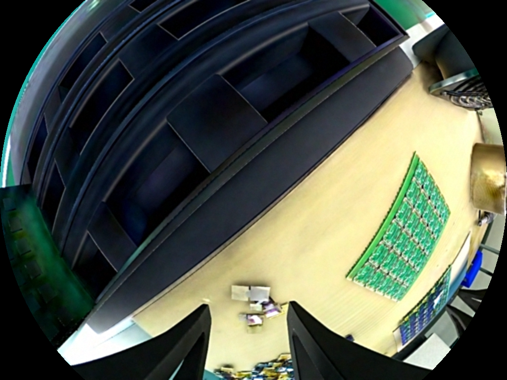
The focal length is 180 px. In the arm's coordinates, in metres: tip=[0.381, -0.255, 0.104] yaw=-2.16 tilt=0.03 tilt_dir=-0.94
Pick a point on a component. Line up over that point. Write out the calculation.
Component: pixel (238, 291)
Where the gripper would land: (249, 279)
Error right in the picture: about -0.007 m
Error up in the picture: about -0.008 m
Picture right, in the arm's axes = (cos(yaw), sin(yaw)) = (cos(-2.16), sin(-2.16)) = (-0.556, -0.831)
Picture up, in the arm's axes = (-sin(yaw), cos(yaw)) = (0.831, -0.556)
Move = error right * picture right + error up * picture up = -0.007 * (-0.556, -0.831) + (-0.008) * (0.831, -0.556) = (-0.003, 0.010) m
Target = tip + move = (0.381, -0.255) + (-0.003, 0.010) = (0.378, -0.245) m
Distance to move = sqrt((-0.003)^2 + 0.010^2) = 0.010 m
Already lined up (within 0.02 m)? 0.010 < 0.02, so yes
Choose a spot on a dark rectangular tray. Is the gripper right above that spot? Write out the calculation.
Dark rectangular tray: pixel (174, 179)
Where the gripper would land: (249, 279)
Error right in the picture: about -0.040 m
Error up in the picture: about 0.066 m
Picture right, in the arm's axes = (cos(yaw), sin(yaw)) = (cos(-2.16), sin(-2.16)) = (-0.556, -0.831)
Picture up, in the arm's axes = (-sin(yaw), cos(yaw)) = (0.831, -0.556)
Move = error right * picture right + error up * picture up = -0.040 * (-0.556, -0.831) + 0.066 * (0.831, -0.556) = (0.077, -0.003) m
Target = tip + move = (0.381, -0.255) + (0.077, -0.003) = (0.458, -0.258) m
Distance to move = sqrt(0.077^2 + (-0.003)^2) = 0.077 m
Lined up (within 0.02 m)? 0.077 >= 0.02, so no
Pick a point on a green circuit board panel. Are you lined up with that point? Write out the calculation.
Green circuit board panel: pixel (405, 243)
Where the gripper would land: (249, 279)
Error right in the picture: about 0.129 m
Error up in the picture: about 0.014 m
Picture right, in the arm's axes = (cos(yaw), sin(yaw)) = (cos(-2.16), sin(-2.16)) = (-0.556, -0.831)
Picture up, in the arm's axes = (-sin(yaw), cos(yaw)) = (0.831, -0.556)
Move = error right * picture right + error up * picture up = 0.129 * (-0.556, -0.831) + 0.014 * (0.831, -0.556) = (-0.060, -0.115) m
Target = tip + move = (0.381, -0.255) + (-0.060, -0.115) = (0.321, -0.370) m
Distance to move = sqrt((-0.060)^2 + (-0.115)^2) = 0.130 m
Lined up (within 0.02 m)? 0.130 >= 0.02, so no
